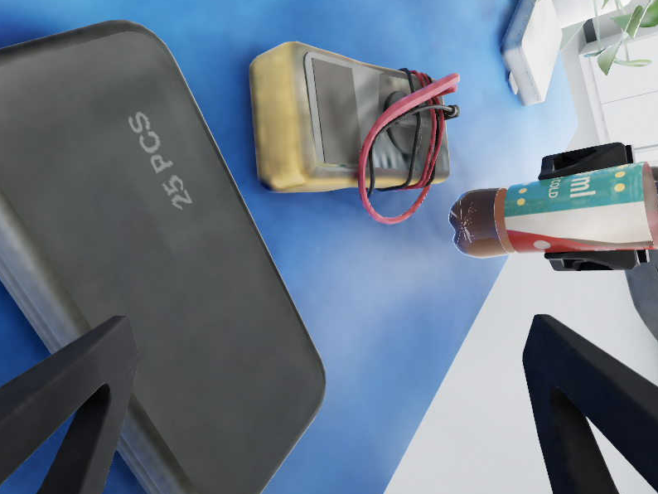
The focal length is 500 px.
<question>How far from the camera would you say the white flat box at column 537, row 48 is, in cm?</question>
<answer>64.0</answer>
<question>The dark grey case at column 73, row 200 is it farther from camera than point column 229, row 471? True or false?</question>
<answer>false</answer>
<question>Guess how far point column 583, row 477 is from the lens. Report lengths in cm.</question>
<answer>9.4</answer>
<question>How far is the white flat box at column 537, row 48 to the dark grey case at column 73, row 200, in cm?</question>
<answer>63.5</answer>
<question>Quick one: depth of point column 69, row 334, in cm?</question>
<answer>17.5</answer>
<question>Please report the distance between the lens and point column 121, row 138. Report lengths in cm.</question>
<answer>18.9</answer>
<question>Depth ordering question: point column 553, row 348 in front of point column 512, row 38 relative to the camera? True or false?</question>
<answer>true</answer>
